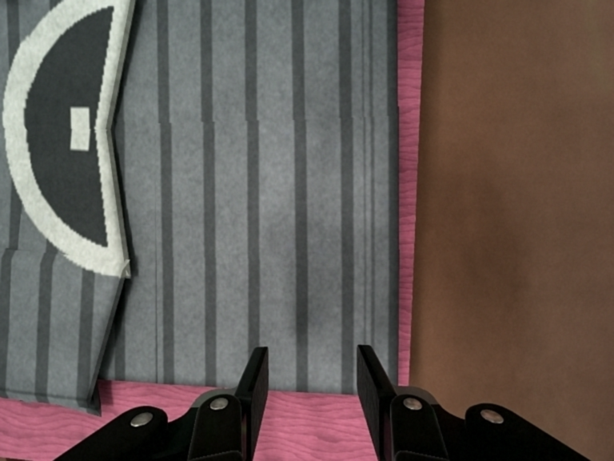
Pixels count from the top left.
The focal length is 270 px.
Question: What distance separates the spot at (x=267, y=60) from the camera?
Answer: The spot at (x=267, y=60) has a depth from the camera of 150 millimeters.

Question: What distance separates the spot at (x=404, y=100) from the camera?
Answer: The spot at (x=404, y=100) has a depth from the camera of 150 millimeters.

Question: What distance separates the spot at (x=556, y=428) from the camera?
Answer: The spot at (x=556, y=428) has a depth from the camera of 229 millimeters.

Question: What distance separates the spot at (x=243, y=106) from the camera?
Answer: The spot at (x=243, y=106) has a depth from the camera of 152 millimeters.

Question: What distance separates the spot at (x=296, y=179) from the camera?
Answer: The spot at (x=296, y=179) has a depth from the camera of 151 millimeters.

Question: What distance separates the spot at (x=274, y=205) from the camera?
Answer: The spot at (x=274, y=205) has a depth from the camera of 153 millimeters.

